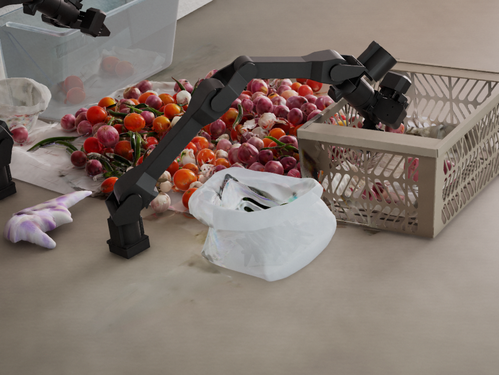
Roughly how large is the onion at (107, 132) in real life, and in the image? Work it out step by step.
Actual size: about 4.9 cm
Endpoints: (107, 125), (107, 146)
Size in pixels = 146 - 125 = 21 px
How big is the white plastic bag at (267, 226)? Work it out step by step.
Actual size: about 28.3 cm
Endpoints: (193, 215), (332, 236)
Size in pixels = sqrt((332 - 193)^2 + (236 - 215)^2) = 141 px
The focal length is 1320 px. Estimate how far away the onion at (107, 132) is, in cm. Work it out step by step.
Depth = focal length * actual size / size in pixels = 1320 * 4.9 / 21 = 308.0 cm
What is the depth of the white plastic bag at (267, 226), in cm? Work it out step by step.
Depth = focal length * actual size / size in pixels = 1320 * 28.3 / 141 = 264.9 cm
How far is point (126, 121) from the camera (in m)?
3.182
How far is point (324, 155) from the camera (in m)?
2.693
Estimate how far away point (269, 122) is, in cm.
311.4
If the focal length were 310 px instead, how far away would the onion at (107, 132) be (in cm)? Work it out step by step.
Depth = focal length * actual size / size in pixels = 310 * 4.9 / 21 = 72.3 cm
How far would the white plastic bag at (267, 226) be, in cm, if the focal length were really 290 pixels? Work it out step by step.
Depth = focal length * actual size / size in pixels = 290 * 28.3 / 141 = 58.2 cm
